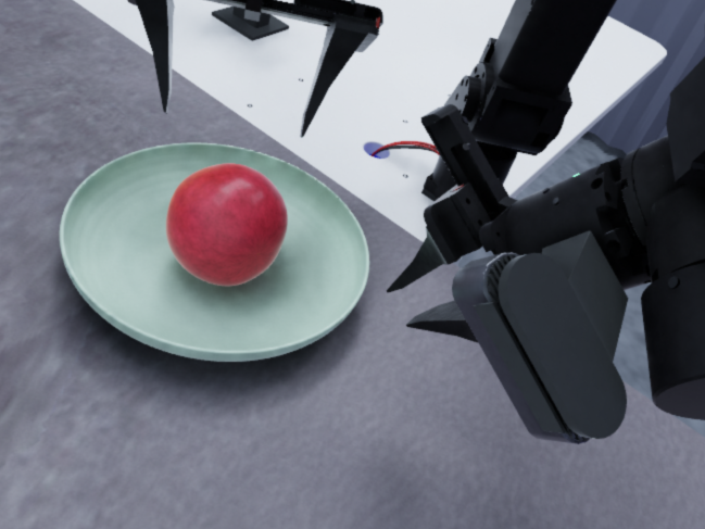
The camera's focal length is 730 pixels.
the red pomegranate @ (x=203, y=226) camera range: 44 cm
the red pomegranate @ (x=203, y=226) width across: 7 cm
